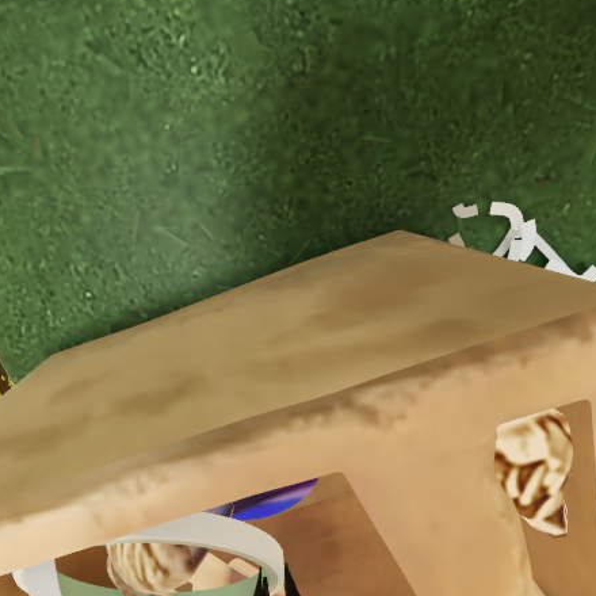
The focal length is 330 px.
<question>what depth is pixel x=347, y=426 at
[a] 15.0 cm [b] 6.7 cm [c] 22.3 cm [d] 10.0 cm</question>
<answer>b</answer>
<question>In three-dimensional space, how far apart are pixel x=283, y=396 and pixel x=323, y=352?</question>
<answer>1.7 cm</answer>
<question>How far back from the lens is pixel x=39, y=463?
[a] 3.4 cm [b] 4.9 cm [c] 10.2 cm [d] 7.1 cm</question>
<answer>d</answer>
